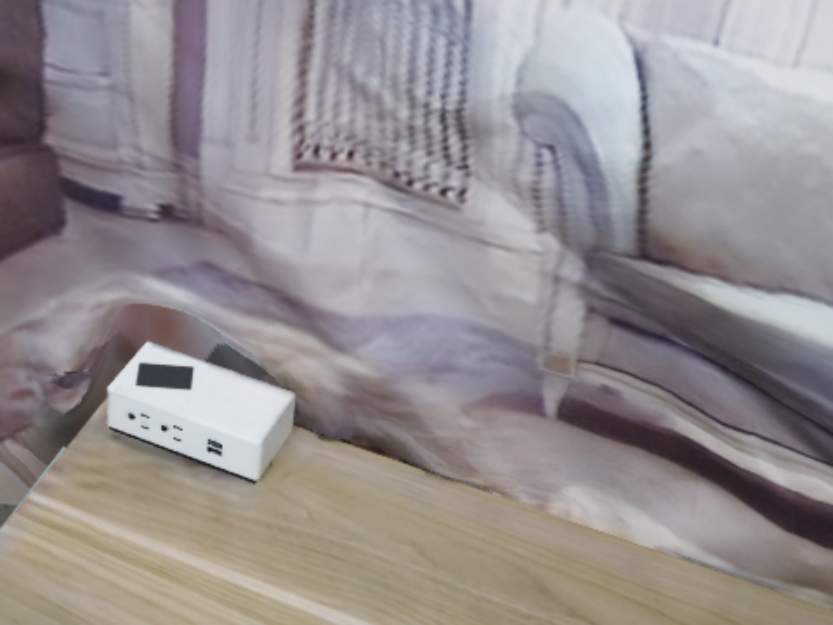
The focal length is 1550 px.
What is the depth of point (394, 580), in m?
1.193
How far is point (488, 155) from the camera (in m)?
1.094
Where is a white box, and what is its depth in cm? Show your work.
Position in the image: (203, 401)
Opposite edges: (115, 378), (284, 442)
Size in the image = √((284 − 115)² + (442 − 378)²) = 181 px
Real size ≈ 14.9 cm
Depth = focal length × real size / size in the image = 1550 × 14.9 / 181 = 127.6 cm
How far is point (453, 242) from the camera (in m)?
1.169
